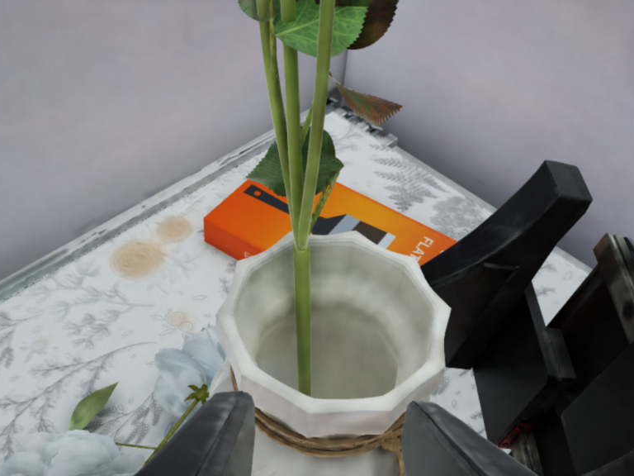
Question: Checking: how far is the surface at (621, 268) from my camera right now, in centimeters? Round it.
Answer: 23 cm.

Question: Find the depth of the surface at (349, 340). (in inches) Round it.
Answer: Close to 11 in.

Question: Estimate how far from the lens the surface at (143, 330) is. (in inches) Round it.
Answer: Somewhere near 19 in.

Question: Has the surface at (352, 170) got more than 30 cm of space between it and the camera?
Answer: Yes

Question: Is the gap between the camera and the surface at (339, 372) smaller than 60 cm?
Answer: Yes

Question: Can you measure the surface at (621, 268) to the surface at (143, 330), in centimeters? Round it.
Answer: They're about 34 cm apart.

